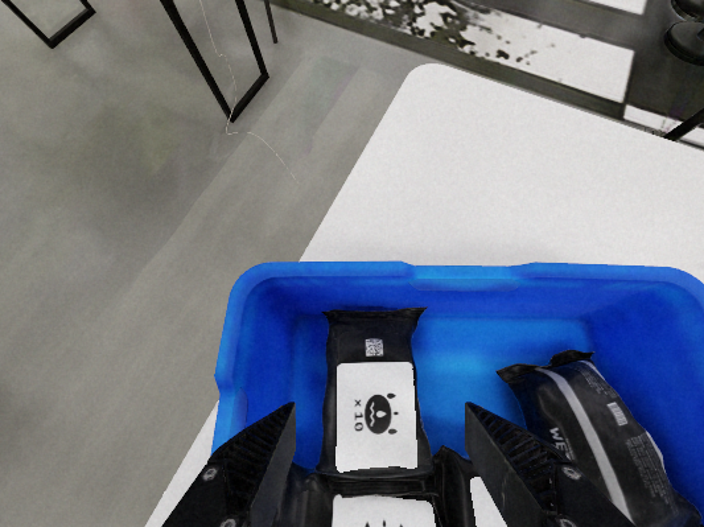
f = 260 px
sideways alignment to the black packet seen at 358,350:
Left: 0.01 m.
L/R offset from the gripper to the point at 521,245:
Right: 0.15 m.
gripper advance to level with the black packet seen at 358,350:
0.04 m.
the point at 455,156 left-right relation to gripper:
Right.
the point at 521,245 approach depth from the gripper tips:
0.11 m.
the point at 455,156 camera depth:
0.30 m.
